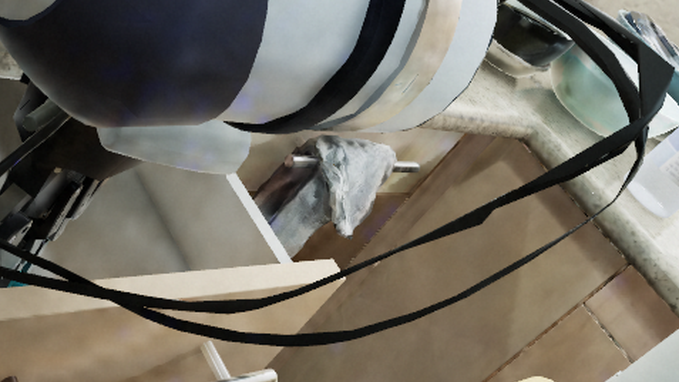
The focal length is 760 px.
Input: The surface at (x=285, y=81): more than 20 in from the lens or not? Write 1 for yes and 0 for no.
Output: 0
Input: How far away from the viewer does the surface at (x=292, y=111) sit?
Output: 9.4 in, roughly.
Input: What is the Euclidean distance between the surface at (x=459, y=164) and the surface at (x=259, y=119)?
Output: Around 30.7 in, point to point.
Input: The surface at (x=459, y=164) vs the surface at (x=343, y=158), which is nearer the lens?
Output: That would be the surface at (x=343, y=158).
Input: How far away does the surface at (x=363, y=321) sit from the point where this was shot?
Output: 44.5 in, roughly.
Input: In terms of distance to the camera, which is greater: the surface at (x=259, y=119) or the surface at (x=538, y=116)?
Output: I'd go with the surface at (x=538, y=116).
